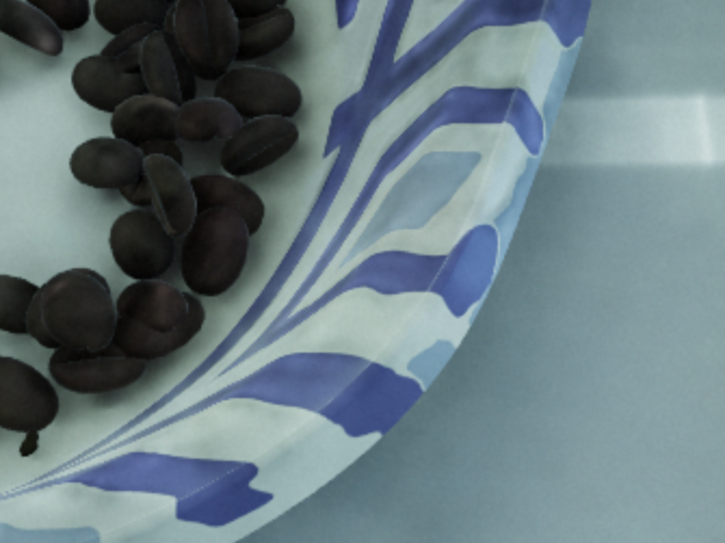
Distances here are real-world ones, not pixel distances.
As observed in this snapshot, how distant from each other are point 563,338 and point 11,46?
0.236ft

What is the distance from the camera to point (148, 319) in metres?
0.180

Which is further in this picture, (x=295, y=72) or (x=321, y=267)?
(x=295, y=72)

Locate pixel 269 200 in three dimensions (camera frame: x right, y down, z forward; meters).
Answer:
(-0.010, -0.008, 0.193)

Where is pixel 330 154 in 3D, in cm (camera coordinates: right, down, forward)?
(-0.4, -1.3, 18.8)

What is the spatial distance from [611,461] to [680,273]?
0.025 meters

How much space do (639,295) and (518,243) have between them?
0.59 inches

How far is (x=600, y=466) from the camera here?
18.2cm

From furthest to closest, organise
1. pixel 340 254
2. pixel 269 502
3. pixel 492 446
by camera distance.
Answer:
pixel 492 446 > pixel 340 254 > pixel 269 502

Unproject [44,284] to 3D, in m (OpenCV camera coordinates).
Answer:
(-0.033, 0.001, 0.183)

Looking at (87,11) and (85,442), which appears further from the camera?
(87,11)

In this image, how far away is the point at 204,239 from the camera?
18.5 cm

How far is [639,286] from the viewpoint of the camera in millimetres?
192

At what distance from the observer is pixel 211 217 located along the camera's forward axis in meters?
0.187

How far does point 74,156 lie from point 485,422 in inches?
2.12

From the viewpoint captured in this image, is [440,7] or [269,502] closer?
[269,502]

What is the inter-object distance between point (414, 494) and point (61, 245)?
0.047 metres

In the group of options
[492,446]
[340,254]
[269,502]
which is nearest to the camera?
[269,502]

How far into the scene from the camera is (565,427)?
18.4cm

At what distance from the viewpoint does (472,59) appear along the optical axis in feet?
0.529

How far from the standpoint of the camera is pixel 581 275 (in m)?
0.193

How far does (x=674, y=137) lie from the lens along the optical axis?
7.95 inches
